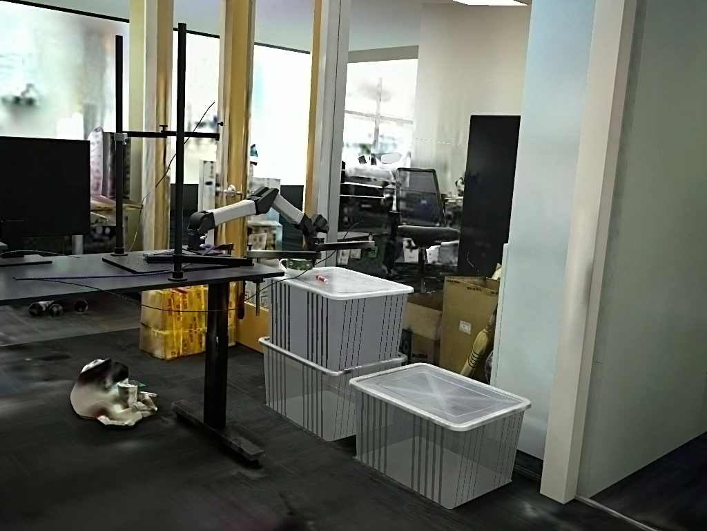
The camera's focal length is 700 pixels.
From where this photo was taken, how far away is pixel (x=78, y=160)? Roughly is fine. about 8 feet
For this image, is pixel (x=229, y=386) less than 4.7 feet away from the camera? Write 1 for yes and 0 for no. 0
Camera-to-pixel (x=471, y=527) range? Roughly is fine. about 8 feet
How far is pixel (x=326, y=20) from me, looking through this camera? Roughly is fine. about 11 feet
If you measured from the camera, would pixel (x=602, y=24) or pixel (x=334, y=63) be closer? pixel (x=602, y=24)
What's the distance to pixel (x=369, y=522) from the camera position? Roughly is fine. about 7 feet
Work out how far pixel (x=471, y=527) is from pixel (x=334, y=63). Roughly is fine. about 7 feet
